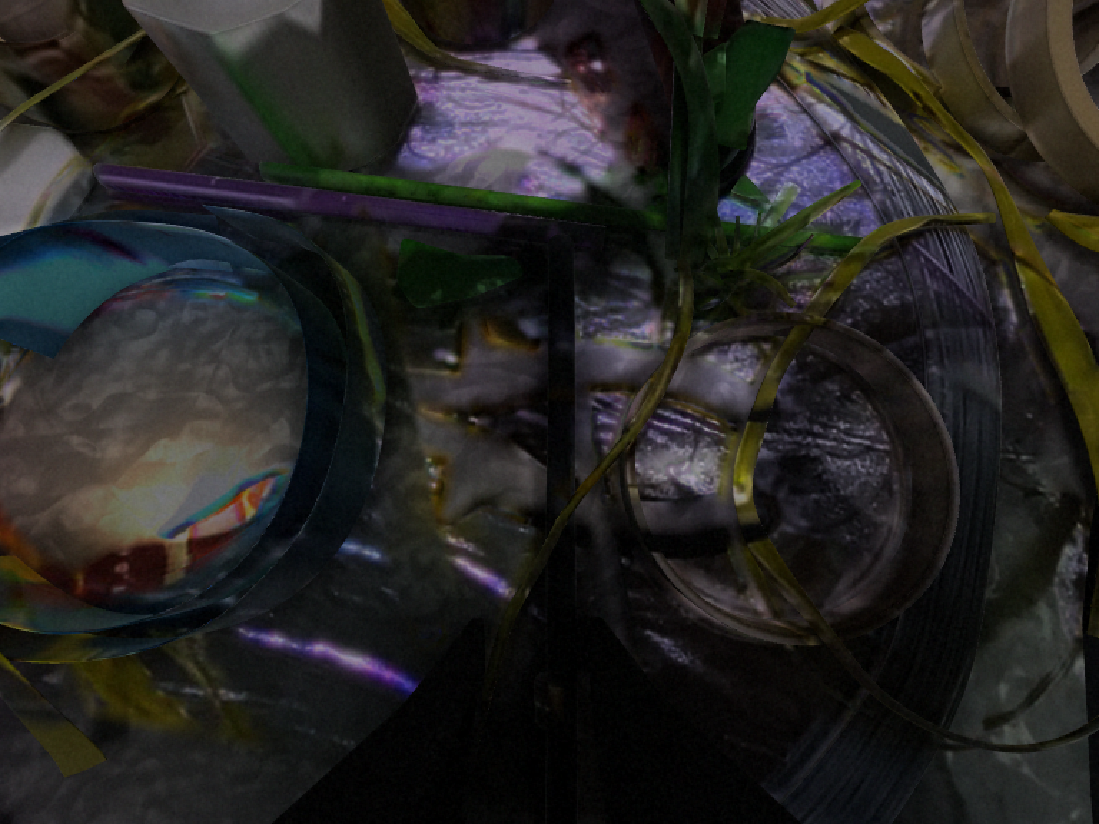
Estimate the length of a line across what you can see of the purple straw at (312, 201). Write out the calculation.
Real span ≈ 15.4 cm
Endpoints: (94, 174), (604, 237)
Apparent span = sqrt((604 - 94)^2 + (237 - 174)^2) = 514 px
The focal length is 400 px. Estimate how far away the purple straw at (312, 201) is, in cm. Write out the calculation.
Distance = focal length * real span / apparent span = 400 * 15.4 / 514 = 12.0 cm
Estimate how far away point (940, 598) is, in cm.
10.2
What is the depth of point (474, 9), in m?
0.123
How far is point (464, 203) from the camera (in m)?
0.121
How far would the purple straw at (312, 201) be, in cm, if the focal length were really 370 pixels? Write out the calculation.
Distance = focal length * real span / apparent span = 370 * 15.4 / 514 = 11.1 cm
